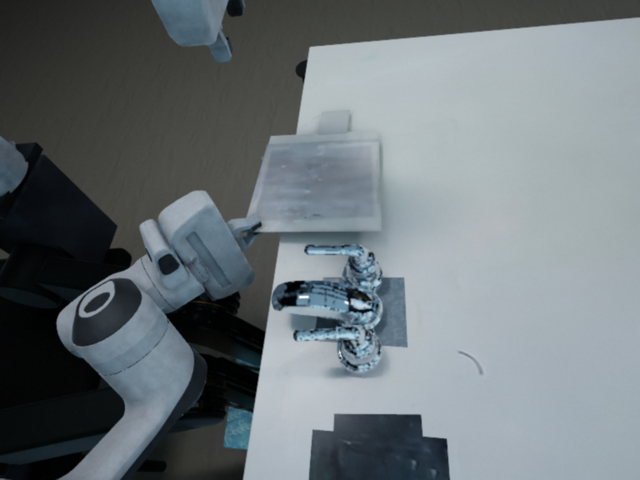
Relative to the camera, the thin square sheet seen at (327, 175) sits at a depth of 64.6 centimeters.
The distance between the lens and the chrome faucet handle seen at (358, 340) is 44.1 centimeters.
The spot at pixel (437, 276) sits 54.9 centimeters from the camera.
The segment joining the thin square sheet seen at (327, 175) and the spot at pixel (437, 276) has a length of 23.2 centimeters.
